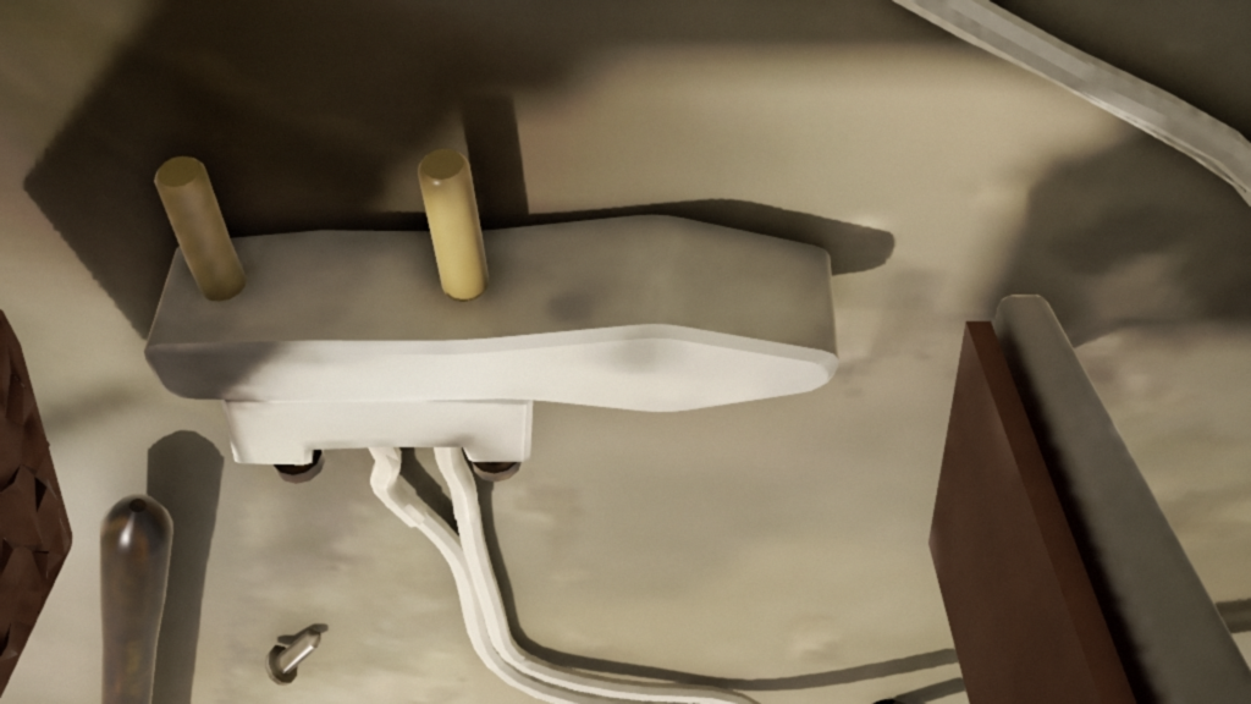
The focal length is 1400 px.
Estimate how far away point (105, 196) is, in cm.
11.9
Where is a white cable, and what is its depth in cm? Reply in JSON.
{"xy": [1076, 64], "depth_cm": 10.1}
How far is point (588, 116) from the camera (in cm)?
11.1
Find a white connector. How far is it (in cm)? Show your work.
Location: (320, 378)
Edges: (154, 319), (834, 310)
Size in pixels = √((834 − 154)² + (319 − 310)²) = 680 px
Actual size ≈ 5.7 cm
Distance from the camera = focal length × actual size / size in pixels = 1400 × 5.7 / 680 = 11.7 cm
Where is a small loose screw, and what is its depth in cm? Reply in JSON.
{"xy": [280, 655], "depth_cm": 19.4}
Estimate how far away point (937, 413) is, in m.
0.147
